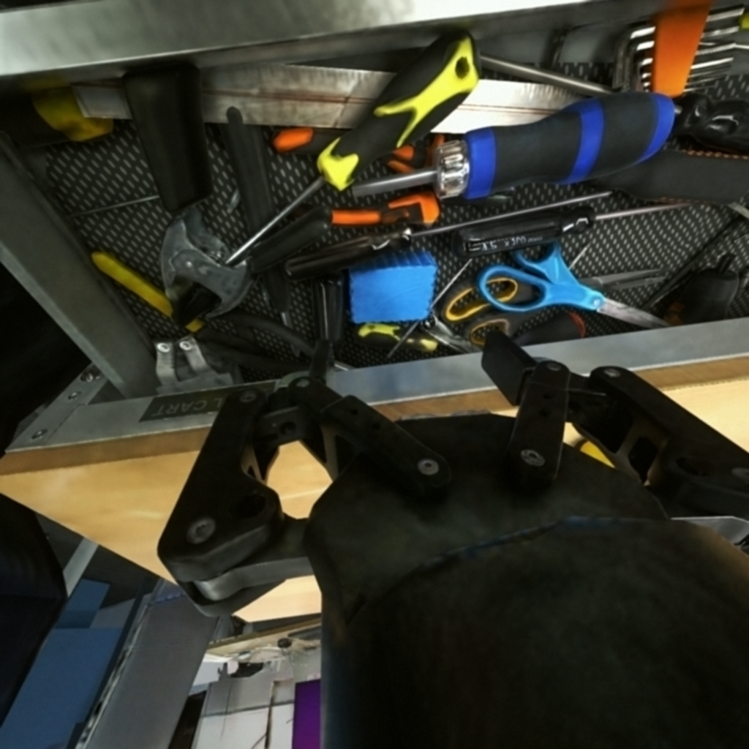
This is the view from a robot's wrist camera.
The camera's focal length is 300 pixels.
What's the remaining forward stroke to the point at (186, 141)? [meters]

Approximately 0.043 m

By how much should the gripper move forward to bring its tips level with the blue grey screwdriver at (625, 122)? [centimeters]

Approximately 4.5 cm

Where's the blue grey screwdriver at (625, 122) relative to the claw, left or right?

Right

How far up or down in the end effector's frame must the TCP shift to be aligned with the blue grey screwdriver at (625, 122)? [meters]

0.104 m up

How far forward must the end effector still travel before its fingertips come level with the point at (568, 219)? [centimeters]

Approximately 7.6 cm

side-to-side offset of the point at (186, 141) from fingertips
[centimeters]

10.7 cm left

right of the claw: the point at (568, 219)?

Yes

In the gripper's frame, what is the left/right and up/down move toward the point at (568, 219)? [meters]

0.126 m right, then 0.056 m up

